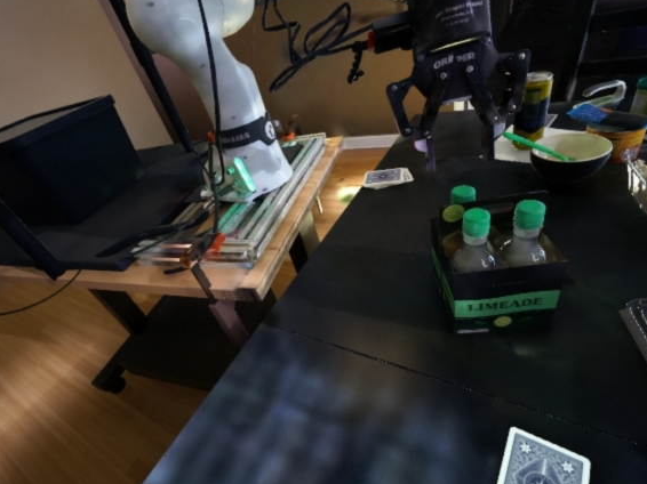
The camera is separated from the playing card at (542,469) by 309 millimeters.
Looking through the camera, the spot at pixel (602,301) is about 431 millimeters away.
Checking the spot at pixel (444,468) against the spot at pixel (350,321), the farther from the camera turns out to be the spot at pixel (350,321).
In this image, the depth of the spot at pixel (310,248) is roughly 834 millimeters.
